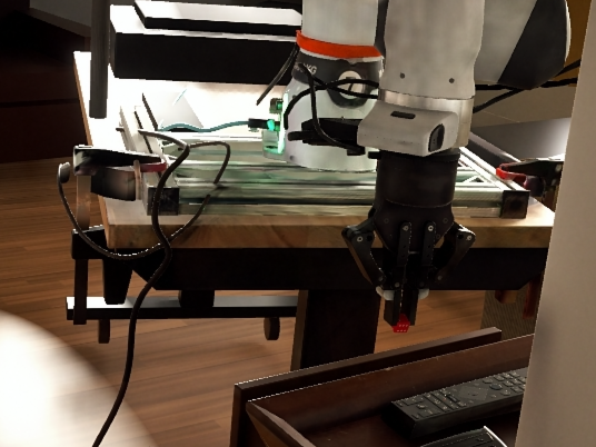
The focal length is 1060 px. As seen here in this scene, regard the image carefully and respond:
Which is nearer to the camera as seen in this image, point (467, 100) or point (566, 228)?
point (566, 228)

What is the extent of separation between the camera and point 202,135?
1541 millimetres

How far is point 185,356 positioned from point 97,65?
1.05 meters

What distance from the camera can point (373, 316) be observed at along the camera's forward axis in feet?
4.59

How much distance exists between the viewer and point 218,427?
226.3 centimetres

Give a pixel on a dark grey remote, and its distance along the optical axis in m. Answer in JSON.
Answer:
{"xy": [421, 421], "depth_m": 0.954}

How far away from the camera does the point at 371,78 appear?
4.415 feet

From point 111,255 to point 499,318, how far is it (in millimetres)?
751

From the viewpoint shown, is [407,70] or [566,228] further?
[407,70]

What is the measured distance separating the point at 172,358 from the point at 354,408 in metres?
1.62

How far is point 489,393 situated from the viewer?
1.00 metres

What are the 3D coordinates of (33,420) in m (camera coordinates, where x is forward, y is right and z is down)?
(2.216, -0.552, 0.413)

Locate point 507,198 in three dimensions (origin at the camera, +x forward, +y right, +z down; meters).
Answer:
(1.409, 0.278, -0.033)

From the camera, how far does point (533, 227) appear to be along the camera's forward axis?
55.17 inches

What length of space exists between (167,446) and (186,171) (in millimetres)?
960

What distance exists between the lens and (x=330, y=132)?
1.02 meters

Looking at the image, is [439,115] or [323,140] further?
[323,140]

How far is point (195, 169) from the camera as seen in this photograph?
137.7 centimetres
